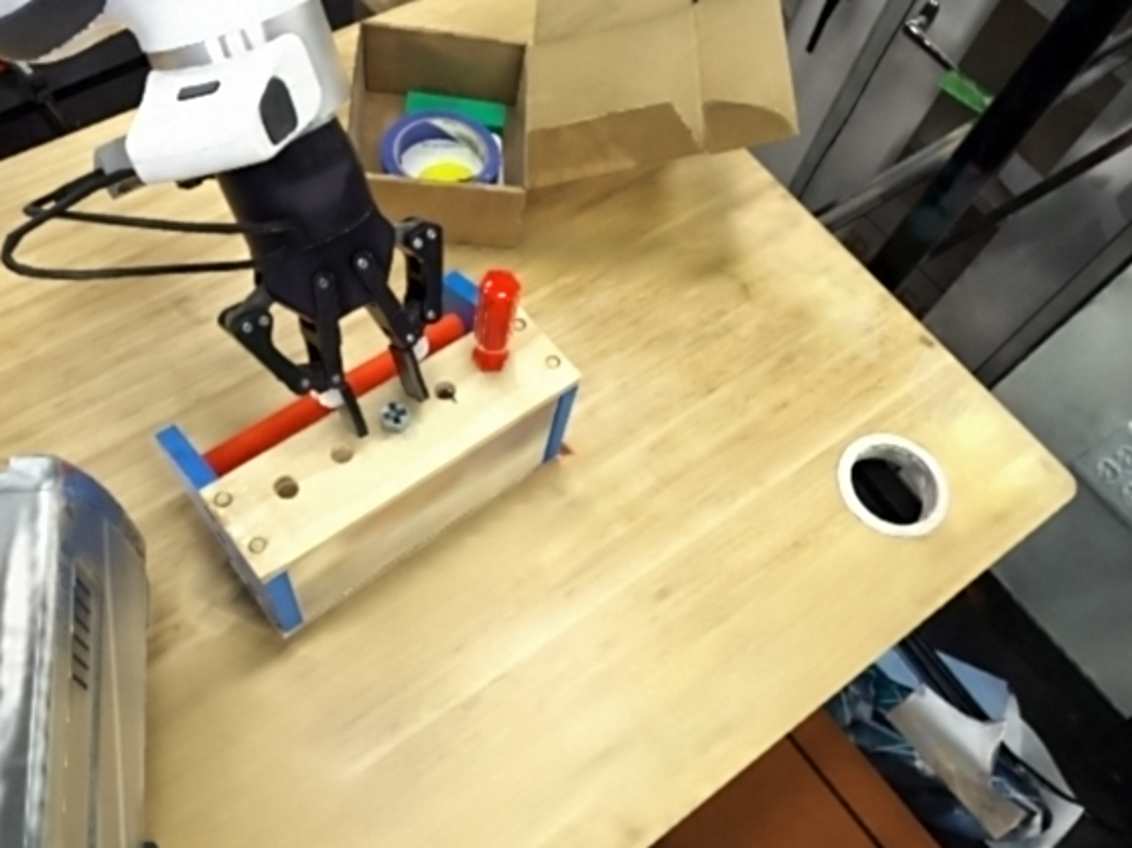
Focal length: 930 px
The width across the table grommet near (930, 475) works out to 0.093 m.
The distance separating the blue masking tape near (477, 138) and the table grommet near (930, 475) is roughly 0.482 m.
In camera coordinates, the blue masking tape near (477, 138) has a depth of 0.810 m.
